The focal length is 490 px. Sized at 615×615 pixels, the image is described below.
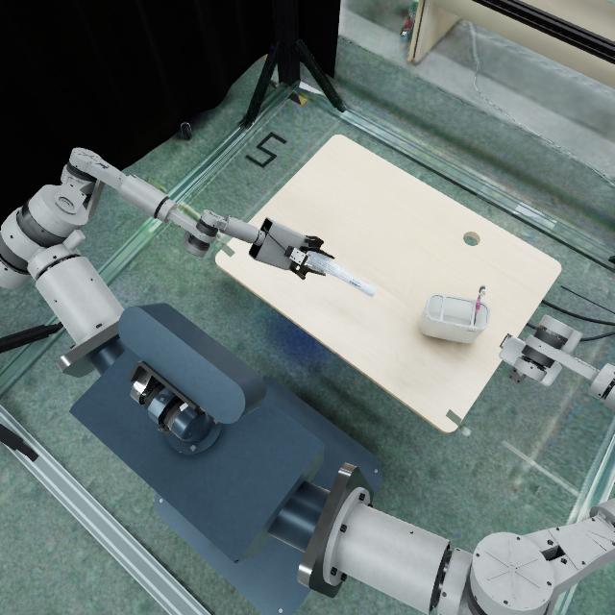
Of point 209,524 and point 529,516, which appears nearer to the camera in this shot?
point 209,524

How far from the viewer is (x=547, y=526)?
1.649m

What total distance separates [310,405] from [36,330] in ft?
3.552

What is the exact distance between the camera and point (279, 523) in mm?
618

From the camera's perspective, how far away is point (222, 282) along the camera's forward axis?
2049mm

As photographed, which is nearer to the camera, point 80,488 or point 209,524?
point 209,524

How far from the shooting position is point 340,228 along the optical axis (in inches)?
57.08

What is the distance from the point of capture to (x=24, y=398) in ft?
6.130

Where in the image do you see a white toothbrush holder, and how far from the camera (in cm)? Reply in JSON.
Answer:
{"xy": [455, 315], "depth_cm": 131.7}

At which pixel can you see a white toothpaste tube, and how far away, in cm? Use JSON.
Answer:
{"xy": [332, 271], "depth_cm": 123.4}

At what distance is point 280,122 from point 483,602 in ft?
7.469

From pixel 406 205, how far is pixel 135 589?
59.07 inches

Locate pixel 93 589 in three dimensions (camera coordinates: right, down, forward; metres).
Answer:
(-0.696, 0.918, 1.604)

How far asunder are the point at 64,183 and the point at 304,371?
1.132 m

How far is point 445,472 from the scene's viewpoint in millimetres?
1726

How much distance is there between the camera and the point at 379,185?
1.509 meters

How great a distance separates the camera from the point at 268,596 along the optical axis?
4.456ft

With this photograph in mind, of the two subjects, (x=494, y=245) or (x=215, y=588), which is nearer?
(x=494, y=245)

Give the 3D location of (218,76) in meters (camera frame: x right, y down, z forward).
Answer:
(-0.423, -1.100, 2.344)
